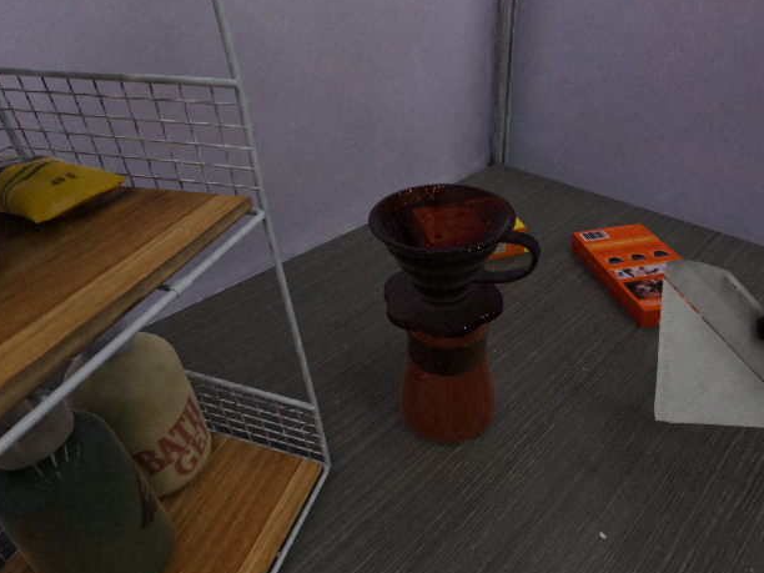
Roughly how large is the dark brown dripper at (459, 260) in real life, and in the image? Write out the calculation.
True size ≈ 12.2 cm
Endpoints: (444, 183), (473, 331)
Size in the image = sqrt((473 - 444)^2 + (331 - 183)^2) = 151 px
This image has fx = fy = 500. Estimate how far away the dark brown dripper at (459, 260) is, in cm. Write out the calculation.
Distance from the camera = focal length * true size / size in the image = 500 * 12.2 / 151 = 40.4 cm
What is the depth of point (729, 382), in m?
0.354
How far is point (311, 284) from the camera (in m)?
0.662
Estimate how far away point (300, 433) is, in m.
0.463
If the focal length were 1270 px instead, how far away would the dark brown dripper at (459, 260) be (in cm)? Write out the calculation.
Distance from the camera = focal length * true size / size in the image = 1270 * 12.2 / 151 = 102.6 cm
